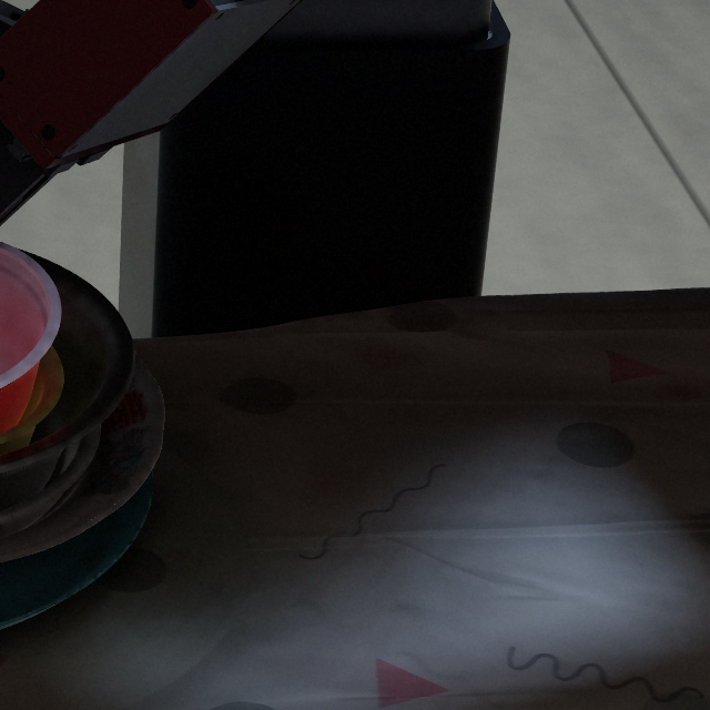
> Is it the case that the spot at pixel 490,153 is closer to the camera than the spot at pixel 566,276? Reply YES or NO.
YES
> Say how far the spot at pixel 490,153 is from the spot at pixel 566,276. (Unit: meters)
About 1.37 metres.
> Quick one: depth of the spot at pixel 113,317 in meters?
I'd estimate 1.07 metres.
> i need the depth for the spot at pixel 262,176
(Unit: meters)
It's 1.34 metres away.
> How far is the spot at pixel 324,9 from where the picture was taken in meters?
Approximately 1.31 metres.
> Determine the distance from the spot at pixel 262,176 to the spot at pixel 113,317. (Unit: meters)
About 0.29 metres.
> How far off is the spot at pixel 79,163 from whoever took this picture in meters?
Maybe 1.06 metres.
